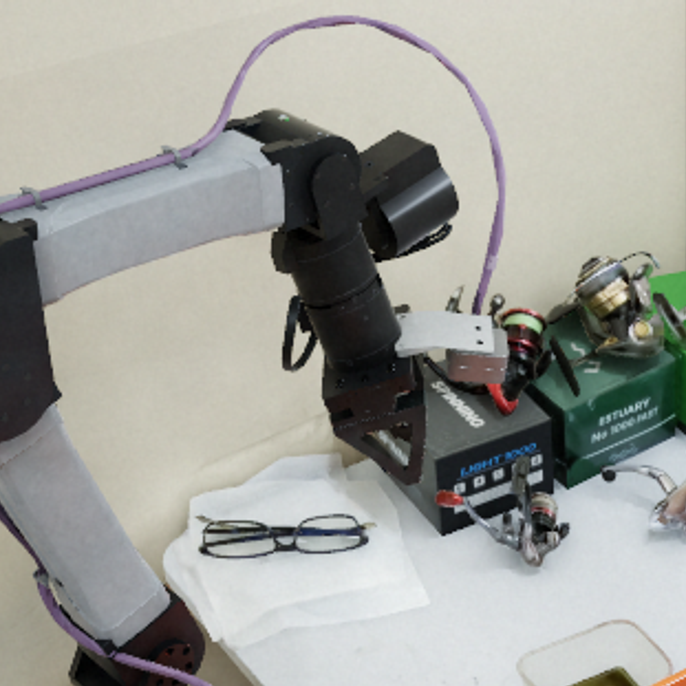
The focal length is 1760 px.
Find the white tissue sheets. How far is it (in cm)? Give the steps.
Location: (318, 484)
Edges: (189, 591), (396, 516)
Apparent span = √((396 − 189)² + (591 − 516)²) = 220 px
Real span ≈ 19.5 cm
Depth = focal length × real span / apparent span = 1760 × 19.5 / 220 = 156.0 cm
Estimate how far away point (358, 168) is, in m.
1.16
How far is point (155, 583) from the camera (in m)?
1.18
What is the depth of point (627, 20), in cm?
164.8
